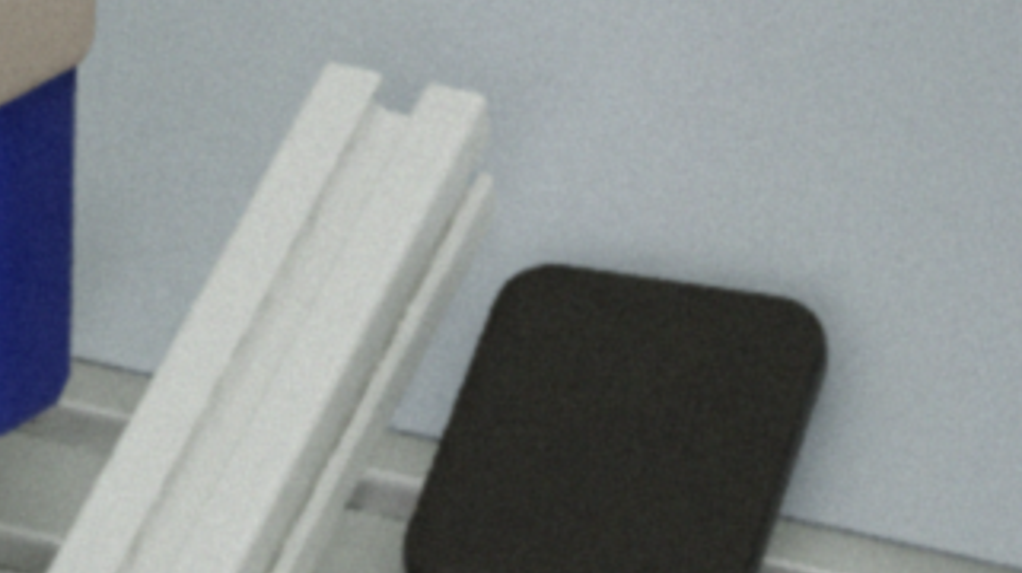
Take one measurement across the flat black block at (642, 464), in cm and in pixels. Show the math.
Real size: about 5.9 cm
Edge pixels: (455, 402), (779, 510)
Size in pixels = sqrt((779 - 455)^2 + (510 - 402)^2) = 342 px
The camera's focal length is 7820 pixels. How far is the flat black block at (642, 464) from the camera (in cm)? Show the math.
Distance = focal length * real size / size in pixels = 7820 * 5.9 / 342 = 134.9 cm
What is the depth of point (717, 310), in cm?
131.8
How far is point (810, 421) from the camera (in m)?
1.31
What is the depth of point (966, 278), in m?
1.33
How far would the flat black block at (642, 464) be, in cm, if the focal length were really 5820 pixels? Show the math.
Distance = focal length * real size / size in pixels = 5820 * 5.9 / 342 = 100.4 cm
